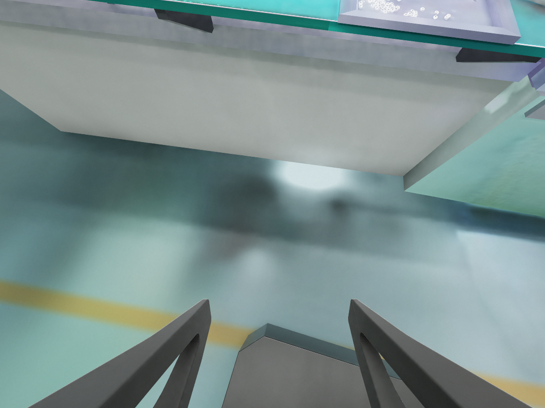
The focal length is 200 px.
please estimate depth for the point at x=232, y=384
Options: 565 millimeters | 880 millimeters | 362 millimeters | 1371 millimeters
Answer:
565 millimeters
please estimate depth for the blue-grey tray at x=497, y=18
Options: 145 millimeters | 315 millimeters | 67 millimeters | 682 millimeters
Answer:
315 millimeters
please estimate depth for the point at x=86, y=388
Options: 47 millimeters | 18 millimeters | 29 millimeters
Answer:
47 millimeters
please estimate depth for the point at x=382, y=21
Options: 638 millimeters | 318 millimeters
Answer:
318 millimeters
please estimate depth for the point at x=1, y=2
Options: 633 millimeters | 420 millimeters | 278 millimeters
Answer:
633 millimeters
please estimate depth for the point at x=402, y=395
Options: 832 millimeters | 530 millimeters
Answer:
530 millimeters
